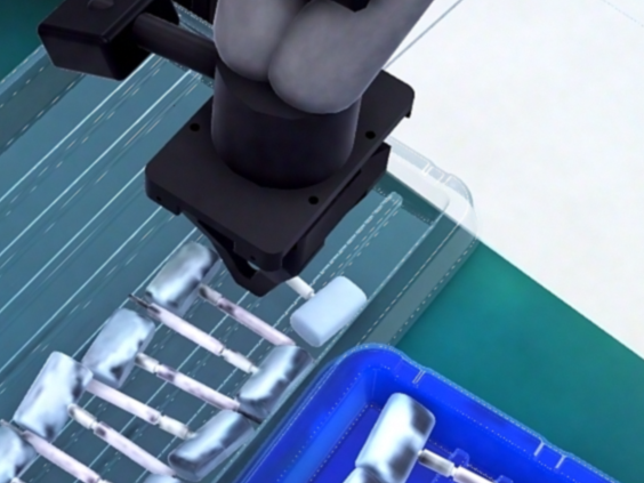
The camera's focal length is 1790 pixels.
For this image, determine the depth of pixel (x=367, y=95).
1. 16.1 in
2. 9.1 in
3. 28.4 in
-> 3. 28.4 in
Estimate the distance from the camera to pixel (x=249, y=48).
1. 25.6 in
2. 17.5 in
-> 1. 25.6 in
Estimate the distance from the camera to pixel (x=547, y=323).
1. 22.0 in
2. 31.7 in
-> 2. 31.7 in
I need to know which of pixel (x=590, y=353) and pixel (x=516, y=54) is farther from the camera.
1. pixel (x=516, y=54)
2. pixel (x=590, y=353)
-> 1. pixel (x=516, y=54)
What's the depth to pixel (x=411, y=61)?
1. 751.2 in
2. 73.0 in
3. 345.4 in
4. 158.8 in
-> 2. 73.0 in
Guess how far pixel (x=642, y=248) is from the lens.
1. 29.3 in
2. 44.9 in
3. 68.8 in
4. 105.3 in
-> 3. 68.8 in
